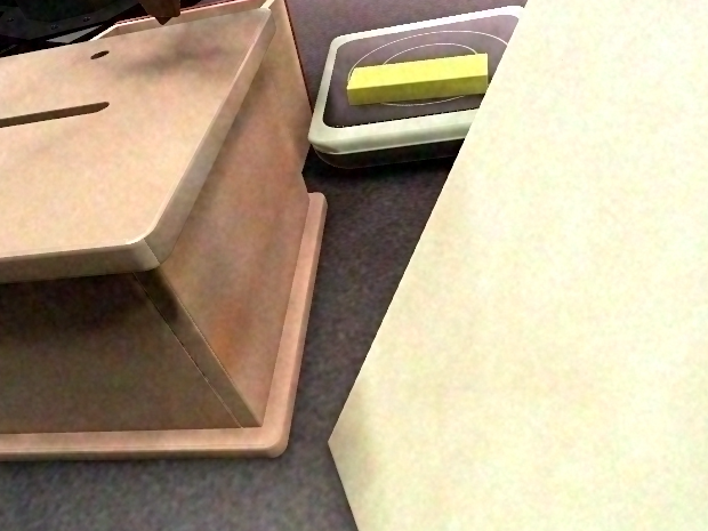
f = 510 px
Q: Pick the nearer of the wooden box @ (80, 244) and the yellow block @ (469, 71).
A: The wooden box.
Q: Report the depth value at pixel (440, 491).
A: Roughly 5.0 inches.
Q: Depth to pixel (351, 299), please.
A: Roughly 9.3 inches.
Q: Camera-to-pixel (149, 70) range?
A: Roughly 7.4 inches.
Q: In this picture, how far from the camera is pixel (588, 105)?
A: Roughly 3.6 inches.
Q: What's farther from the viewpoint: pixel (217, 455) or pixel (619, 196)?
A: Pixel (217, 455).
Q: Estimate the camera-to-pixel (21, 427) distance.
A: Roughly 7.9 inches.
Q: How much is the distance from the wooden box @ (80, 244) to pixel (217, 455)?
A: Roughly 4.1 inches.
